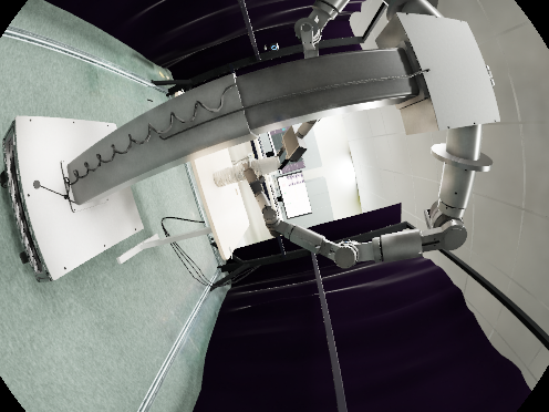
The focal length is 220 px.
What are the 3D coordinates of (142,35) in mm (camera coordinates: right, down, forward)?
(-1073, -1393, 1184)

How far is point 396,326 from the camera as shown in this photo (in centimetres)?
129.7

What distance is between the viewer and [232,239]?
1.097 metres

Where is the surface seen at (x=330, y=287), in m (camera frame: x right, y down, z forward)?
(0.533, 0.771, 1.948)

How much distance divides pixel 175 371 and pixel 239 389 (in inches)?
19.28

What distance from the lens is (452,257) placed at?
4.492 ft

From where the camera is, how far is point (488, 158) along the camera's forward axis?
43.7 centimetres

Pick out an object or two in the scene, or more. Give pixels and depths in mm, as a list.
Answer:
- white paper cup [271,162]: 1003 mm

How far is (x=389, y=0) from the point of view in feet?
1.375

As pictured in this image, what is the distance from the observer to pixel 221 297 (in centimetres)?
237.3

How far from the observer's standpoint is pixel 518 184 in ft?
2.807

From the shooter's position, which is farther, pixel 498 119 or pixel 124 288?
pixel 124 288

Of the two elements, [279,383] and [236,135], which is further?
[279,383]

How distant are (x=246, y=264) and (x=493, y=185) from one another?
2.590 meters

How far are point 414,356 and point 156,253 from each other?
2044 mm

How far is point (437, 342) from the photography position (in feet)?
3.461

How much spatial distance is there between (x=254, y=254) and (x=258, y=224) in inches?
14.68
